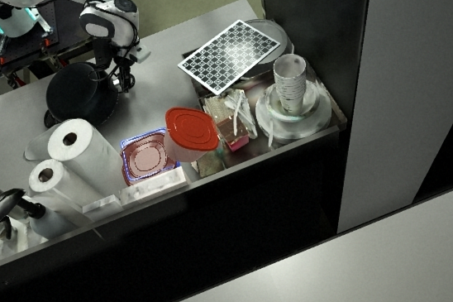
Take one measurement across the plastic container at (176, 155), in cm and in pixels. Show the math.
Actual size ≈ 11.6 cm
Edges: (163, 138), (196, 160)
Size in the image = √((196 − 163)² + (160 − 138)²) = 40 px
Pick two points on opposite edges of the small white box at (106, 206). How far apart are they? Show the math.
Actual size ≈ 9.5 cm
Edges: (86, 215), (120, 201)
Size in the image = √((120 − 86)² + (215 − 201)²) = 37 px
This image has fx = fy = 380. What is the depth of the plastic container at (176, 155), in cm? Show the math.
Distance = focal length × actual size ÷ size in the image = 380 × 11.6 ÷ 40 = 110.2 cm
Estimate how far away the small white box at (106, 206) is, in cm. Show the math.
Distance = focal length × actual size ÷ size in the image = 380 × 9.5 ÷ 37 = 97.6 cm
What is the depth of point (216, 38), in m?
1.338
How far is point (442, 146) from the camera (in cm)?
144.0
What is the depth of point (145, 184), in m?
1.065
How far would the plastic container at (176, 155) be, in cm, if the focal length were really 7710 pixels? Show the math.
Distance = focal length × actual size ÷ size in the image = 7710 × 11.6 ÷ 40 = 2235.9 cm
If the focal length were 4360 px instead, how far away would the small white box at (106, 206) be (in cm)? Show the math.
Distance = focal length × actual size ÷ size in the image = 4360 × 9.5 ÷ 37 = 1119.5 cm
